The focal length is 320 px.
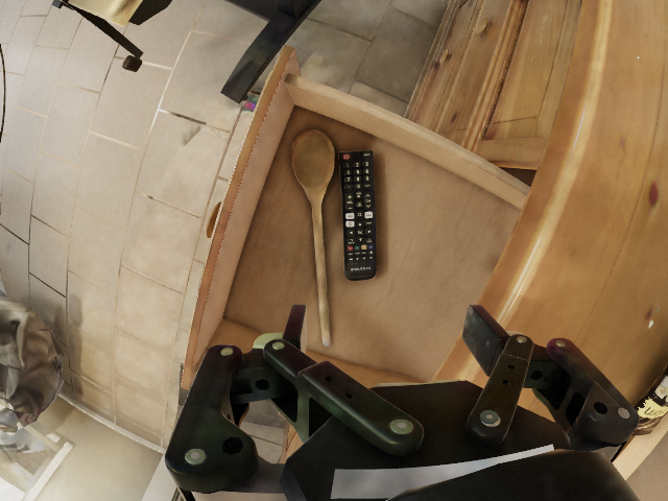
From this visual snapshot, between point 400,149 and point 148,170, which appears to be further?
point 148,170

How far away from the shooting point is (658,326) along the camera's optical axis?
20.2cm

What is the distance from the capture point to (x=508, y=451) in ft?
0.203

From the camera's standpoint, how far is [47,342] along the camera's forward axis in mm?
928

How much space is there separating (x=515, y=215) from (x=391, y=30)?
2.689 feet

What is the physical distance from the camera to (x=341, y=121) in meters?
0.382

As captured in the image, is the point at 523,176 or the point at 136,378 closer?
the point at 523,176

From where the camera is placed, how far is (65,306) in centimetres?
113.0

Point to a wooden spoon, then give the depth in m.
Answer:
(315, 176), 0.395 m

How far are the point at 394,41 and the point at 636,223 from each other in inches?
38.75

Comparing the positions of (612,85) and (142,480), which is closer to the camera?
(612,85)

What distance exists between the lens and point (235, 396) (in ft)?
0.342

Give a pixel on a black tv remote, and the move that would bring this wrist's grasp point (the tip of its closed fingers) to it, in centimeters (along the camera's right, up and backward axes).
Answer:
(353, 174), offset (-0.4, 12.6, -21.3)

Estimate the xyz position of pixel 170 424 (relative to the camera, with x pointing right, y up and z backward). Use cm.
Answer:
(-82.9, -88.2, -129.8)

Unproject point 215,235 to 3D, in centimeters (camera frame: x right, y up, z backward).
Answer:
(-10.9, 1.4, -27.9)

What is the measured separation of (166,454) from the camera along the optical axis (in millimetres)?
59

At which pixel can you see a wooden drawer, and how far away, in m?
[440, 79], 0.700 m

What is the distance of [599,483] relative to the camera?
2.5 cm

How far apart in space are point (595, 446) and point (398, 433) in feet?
0.224

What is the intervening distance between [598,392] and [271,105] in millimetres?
292
